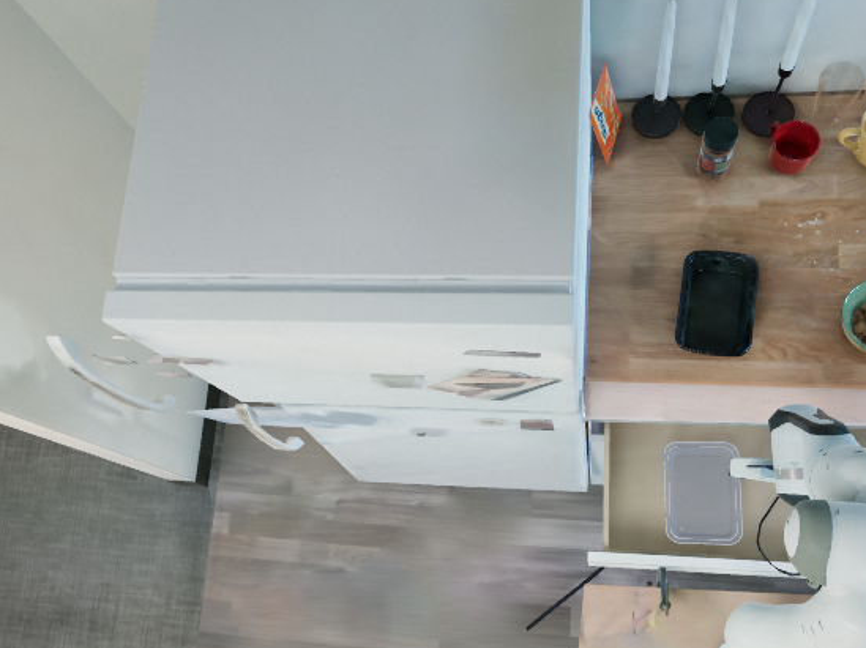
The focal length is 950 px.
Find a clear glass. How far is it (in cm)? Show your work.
Location: (843, 85)
Opposite edges: (813, 119), (854, 63)
Apparent size = sqrt((854 - 813)^2 + (119 - 63)^2) = 69 px
Physical size ≈ 13.7 cm
Depth = focal length * physical size / apparent size = 950 * 13.7 / 69 = 188.6 cm
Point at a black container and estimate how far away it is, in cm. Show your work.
Location: (710, 295)
Opposite edges: (711, 356), (722, 250)
Apparent size = sqrt((722 - 711)^2 + (356 - 250)^2) = 107 px
Physical size ≈ 22.4 cm
Depth = focal length * physical size / apparent size = 950 * 22.4 / 107 = 198.9 cm
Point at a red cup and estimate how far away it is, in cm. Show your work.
Location: (786, 137)
Opposite edges: (795, 119), (795, 173)
Apparent size = 173 - 119 = 54 px
Physical size ≈ 10.7 cm
Depth = focal length * physical size / apparent size = 950 * 10.7 / 54 = 188.2 cm
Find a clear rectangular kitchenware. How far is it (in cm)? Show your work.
Location: (718, 517)
Opposite edges: (703, 441), (703, 543)
Apparent size = 543 - 441 = 102 px
Physical size ≈ 21.4 cm
Depth = focal length * physical size / apparent size = 950 * 21.4 / 102 = 199.3 cm
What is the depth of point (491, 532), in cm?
284.7
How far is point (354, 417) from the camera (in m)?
1.888
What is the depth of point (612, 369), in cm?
197.2
